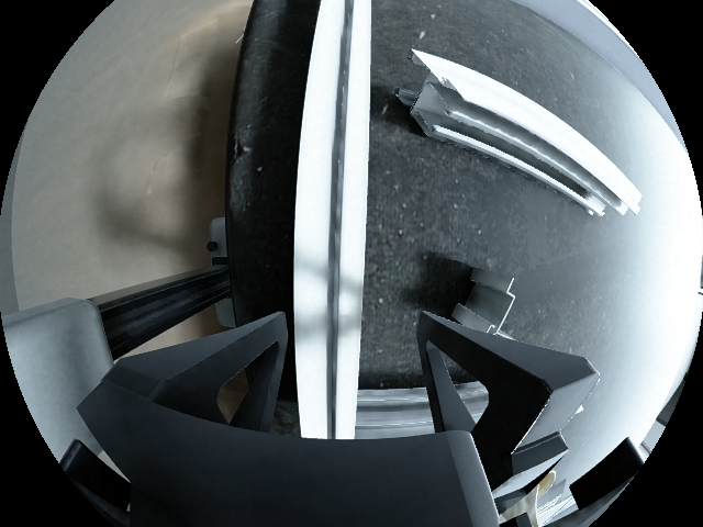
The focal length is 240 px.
Checking the point at (187,203) against the white frame profile seen at (320,232), the farther from the camera turns out to be the point at (187,203).
Checking the point at (448,249) against the grey corner connector seen at (492,291), the farther from the camera turns out to be the point at (448,249).
Checking the point at (520,177) against the point at (346,1), the farther from the camera turns out to be the point at (520,177).
